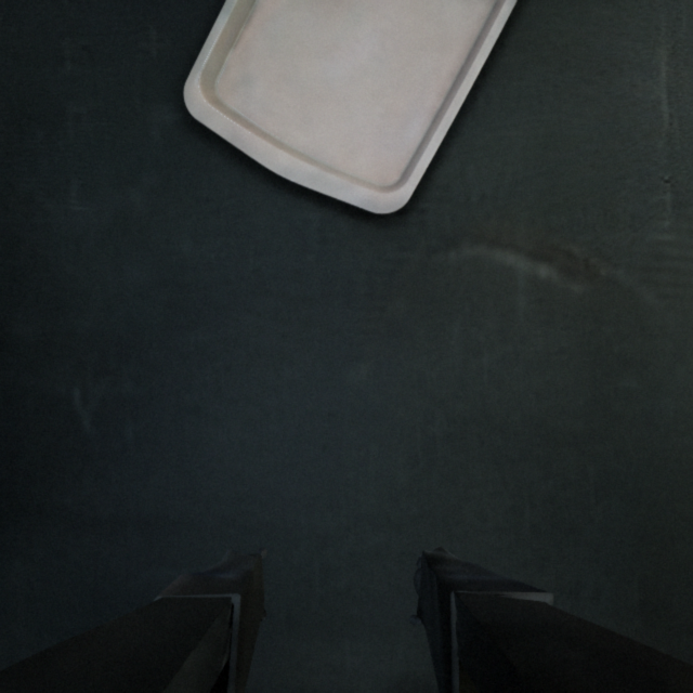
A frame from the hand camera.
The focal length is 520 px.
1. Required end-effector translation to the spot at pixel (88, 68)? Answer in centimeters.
Left: 15.6 cm, up: 16.7 cm and forward: 24.6 cm.
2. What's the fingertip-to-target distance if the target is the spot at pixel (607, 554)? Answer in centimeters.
26.9 cm.
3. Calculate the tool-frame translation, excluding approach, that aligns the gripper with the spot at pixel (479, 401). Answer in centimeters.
Right: 8.2 cm and down: 3.0 cm.
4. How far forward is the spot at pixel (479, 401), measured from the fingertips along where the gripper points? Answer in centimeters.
20.1 cm.
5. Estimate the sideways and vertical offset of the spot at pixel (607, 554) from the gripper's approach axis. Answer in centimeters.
Right: 16.0 cm and down: 12.1 cm.
